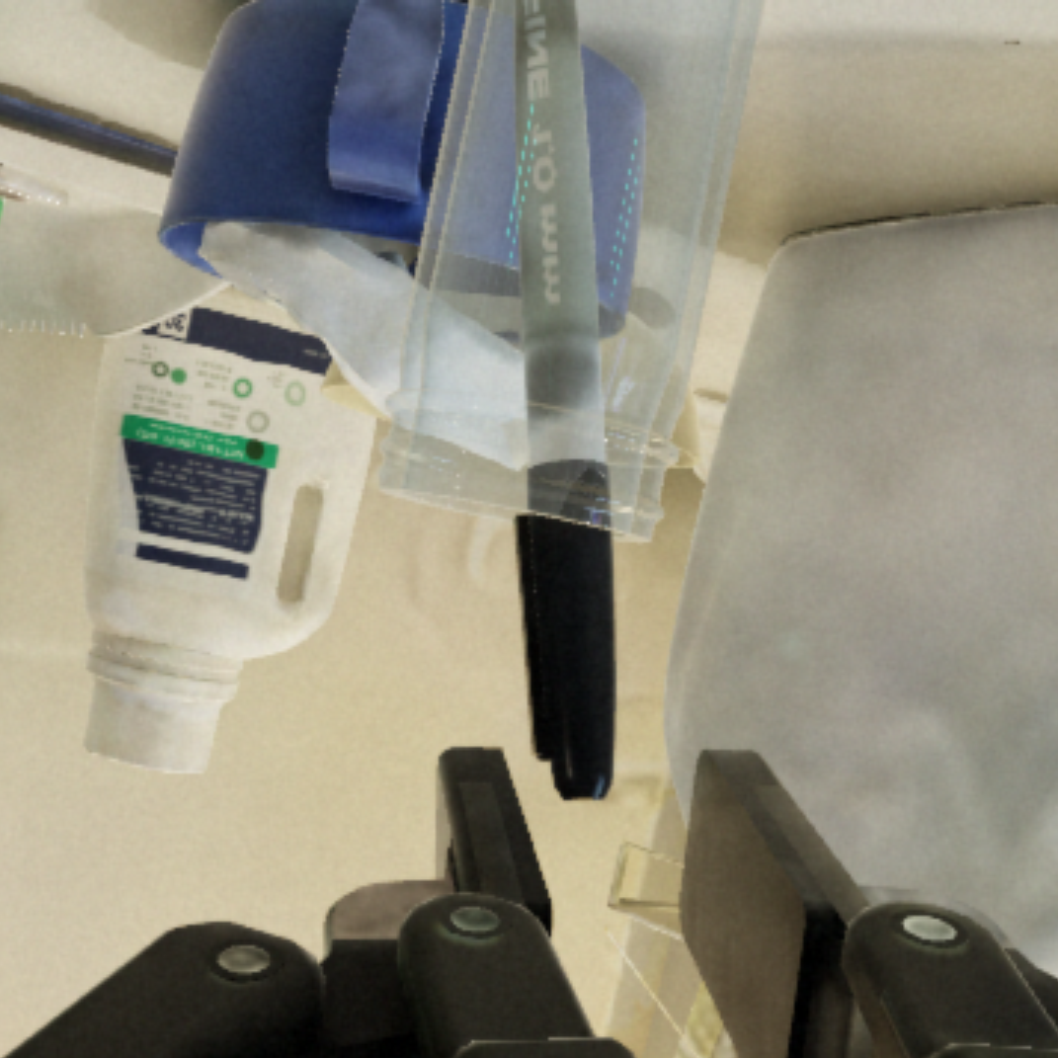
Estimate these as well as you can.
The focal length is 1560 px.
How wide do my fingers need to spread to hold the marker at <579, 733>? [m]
It's about 0.013 meters across.
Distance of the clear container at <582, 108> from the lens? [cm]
22.0 centimeters from the camera.
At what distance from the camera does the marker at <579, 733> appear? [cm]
It's 22.1 centimeters away.
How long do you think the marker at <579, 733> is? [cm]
4.0 centimeters or so.
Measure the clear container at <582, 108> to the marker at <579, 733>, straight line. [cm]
Close to 8.8 centimeters.
